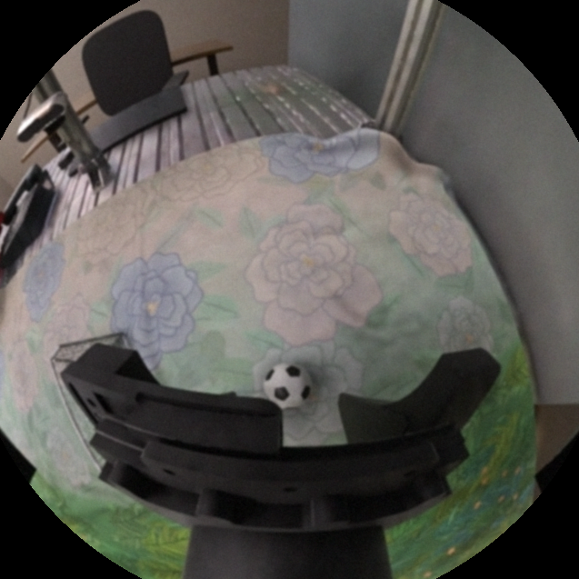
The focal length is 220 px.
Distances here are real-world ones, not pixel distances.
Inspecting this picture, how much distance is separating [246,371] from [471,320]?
24.0 centimetres

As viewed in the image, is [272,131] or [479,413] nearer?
[479,413]

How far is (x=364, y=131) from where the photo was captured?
0.222m

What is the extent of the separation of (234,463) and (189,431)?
0.011 meters

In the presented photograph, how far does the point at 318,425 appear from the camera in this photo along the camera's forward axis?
0.161 metres

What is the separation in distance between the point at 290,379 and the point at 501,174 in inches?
13.24

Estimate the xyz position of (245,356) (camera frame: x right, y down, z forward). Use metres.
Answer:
(-0.036, 0.056, 0.178)

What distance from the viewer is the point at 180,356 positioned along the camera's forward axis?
17.6 centimetres

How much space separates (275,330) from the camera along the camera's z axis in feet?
0.609

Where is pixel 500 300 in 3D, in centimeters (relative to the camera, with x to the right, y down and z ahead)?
(27.3, 1.4, 19.8)

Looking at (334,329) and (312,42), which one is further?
(312,42)

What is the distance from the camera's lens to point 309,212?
8.80 inches

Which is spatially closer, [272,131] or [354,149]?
[354,149]

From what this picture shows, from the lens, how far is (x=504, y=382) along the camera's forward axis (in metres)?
0.165

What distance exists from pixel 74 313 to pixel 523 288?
1.904ft

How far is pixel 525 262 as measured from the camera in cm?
17.2

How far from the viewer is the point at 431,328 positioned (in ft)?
0.614
